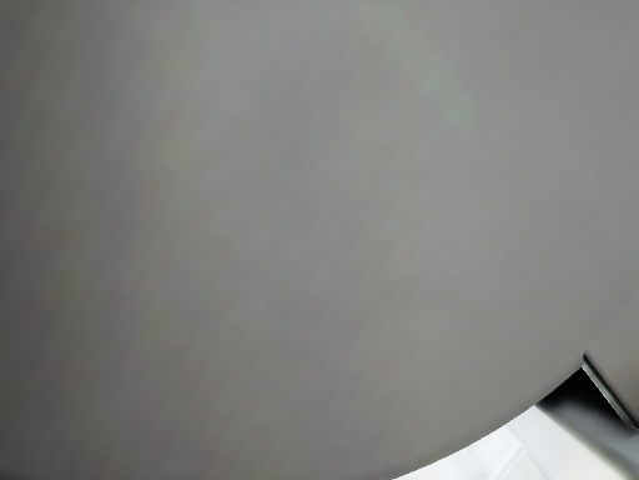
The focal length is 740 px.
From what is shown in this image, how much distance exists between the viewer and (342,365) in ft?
0.207

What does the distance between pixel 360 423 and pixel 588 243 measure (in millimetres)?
29

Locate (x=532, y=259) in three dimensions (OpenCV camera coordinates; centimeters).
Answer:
(2.0, 0.2, 7.0)

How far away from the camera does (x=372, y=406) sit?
0.065m

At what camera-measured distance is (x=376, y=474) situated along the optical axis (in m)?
0.066

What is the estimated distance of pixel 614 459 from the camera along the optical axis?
0.265 ft

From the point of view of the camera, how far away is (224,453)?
0.059 metres

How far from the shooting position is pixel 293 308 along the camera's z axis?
60 mm

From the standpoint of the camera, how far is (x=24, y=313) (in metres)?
0.052

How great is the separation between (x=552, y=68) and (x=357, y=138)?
0.022 meters

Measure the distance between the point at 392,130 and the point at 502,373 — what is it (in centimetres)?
2.6

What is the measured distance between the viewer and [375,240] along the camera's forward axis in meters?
0.063

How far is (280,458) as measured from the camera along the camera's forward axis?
0.062 metres

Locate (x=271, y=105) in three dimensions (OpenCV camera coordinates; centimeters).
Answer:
(-0.4, -1.1, 5.8)

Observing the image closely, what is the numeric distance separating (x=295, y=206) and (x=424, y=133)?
0.045 ft

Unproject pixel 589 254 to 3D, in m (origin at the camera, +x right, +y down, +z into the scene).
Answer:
(0.027, 0.001, 0.073)

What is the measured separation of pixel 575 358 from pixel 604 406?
0.012m

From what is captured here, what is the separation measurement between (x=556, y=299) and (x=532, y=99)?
0.020m
